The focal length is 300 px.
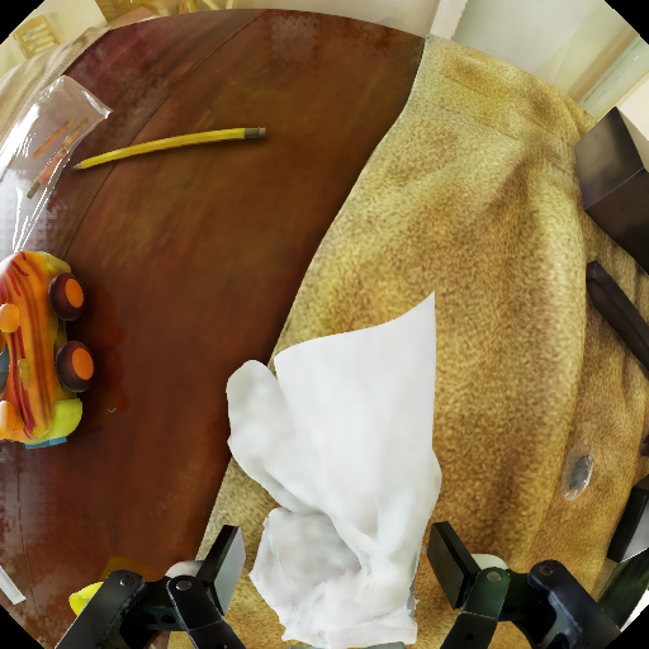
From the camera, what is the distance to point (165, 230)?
0.153 m

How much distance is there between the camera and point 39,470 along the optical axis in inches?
5.03

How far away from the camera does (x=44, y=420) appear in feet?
0.327

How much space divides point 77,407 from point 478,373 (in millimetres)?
224

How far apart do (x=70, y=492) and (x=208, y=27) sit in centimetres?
44.4

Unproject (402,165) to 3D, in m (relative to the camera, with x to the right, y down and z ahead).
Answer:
(0.047, -0.095, 0.154)

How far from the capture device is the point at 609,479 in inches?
4.90

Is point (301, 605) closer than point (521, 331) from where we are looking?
Yes

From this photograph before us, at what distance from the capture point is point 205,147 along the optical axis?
161mm

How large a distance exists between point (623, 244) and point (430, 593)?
11.71 inches

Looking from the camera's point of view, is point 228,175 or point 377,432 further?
point 228,175

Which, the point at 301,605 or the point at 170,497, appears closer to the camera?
the point at 301,605

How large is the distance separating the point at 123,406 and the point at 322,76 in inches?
10.61

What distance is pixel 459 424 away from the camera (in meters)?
0.135

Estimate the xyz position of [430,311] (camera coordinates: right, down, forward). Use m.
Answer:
(0.029, -0.004, 0.079)

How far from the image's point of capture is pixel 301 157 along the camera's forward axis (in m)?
0.162

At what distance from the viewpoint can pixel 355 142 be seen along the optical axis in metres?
0.166
